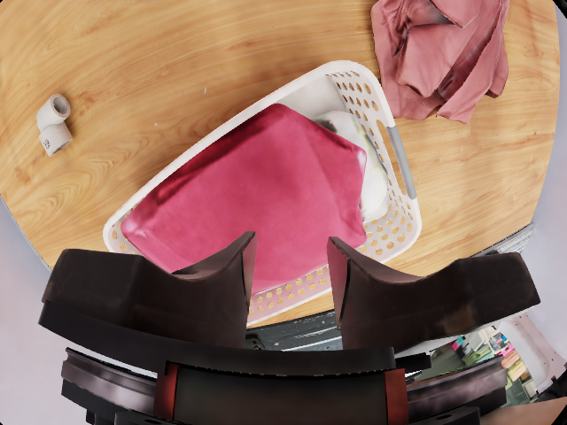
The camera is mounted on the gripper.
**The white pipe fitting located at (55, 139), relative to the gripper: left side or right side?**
left

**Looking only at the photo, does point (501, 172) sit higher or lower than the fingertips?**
higher

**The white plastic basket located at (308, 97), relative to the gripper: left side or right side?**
right

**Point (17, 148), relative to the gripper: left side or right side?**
left

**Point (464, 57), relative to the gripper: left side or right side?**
right

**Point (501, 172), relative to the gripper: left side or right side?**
right

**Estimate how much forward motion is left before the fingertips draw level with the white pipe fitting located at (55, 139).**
8.8 cm

